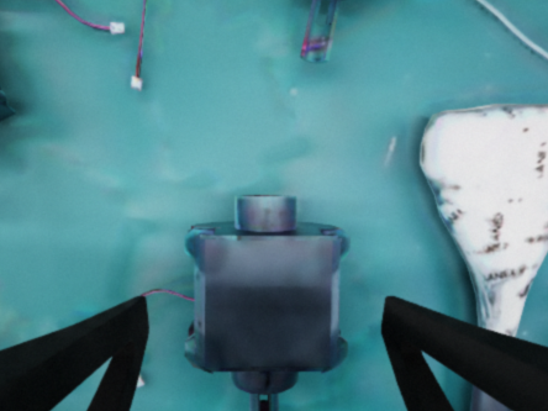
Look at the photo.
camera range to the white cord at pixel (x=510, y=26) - 19.4 cm
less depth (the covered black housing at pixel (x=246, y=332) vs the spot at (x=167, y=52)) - the covered black housing at pixel (x=246, y=332)
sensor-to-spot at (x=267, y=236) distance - 13.8 cm
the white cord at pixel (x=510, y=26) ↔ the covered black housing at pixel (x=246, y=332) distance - 20.5 cm
